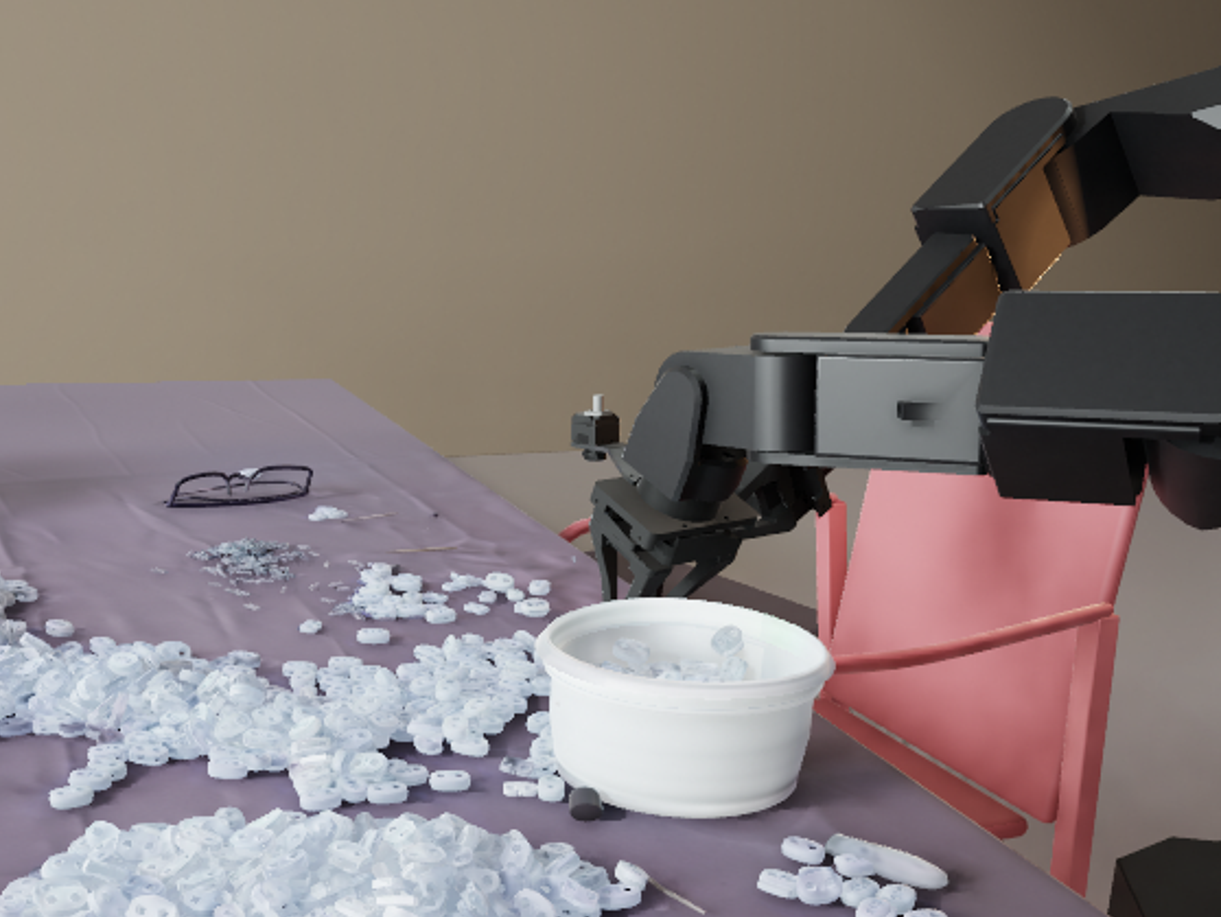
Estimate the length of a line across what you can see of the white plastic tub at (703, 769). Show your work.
True size ≈ 14.6 cm
Edge pixels: (549, 696), (811, 719)
Size in pixels = sqrt((811 - 549)^2 + (719 - 696)^2) = 263 px
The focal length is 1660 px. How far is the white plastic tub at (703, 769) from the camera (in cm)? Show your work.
Distance from the camera = focal length * true size / size in pixels = 1660 * 14.6 / 263 = 92.2 cm
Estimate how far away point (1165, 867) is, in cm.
147.6
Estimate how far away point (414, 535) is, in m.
1.441
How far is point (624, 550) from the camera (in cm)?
108.9
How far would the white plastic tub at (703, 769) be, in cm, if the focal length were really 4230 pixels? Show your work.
Distance from the camera = focal length * true size / size in pixels = 4230 * 14.6 / 263 = 234.8 cm
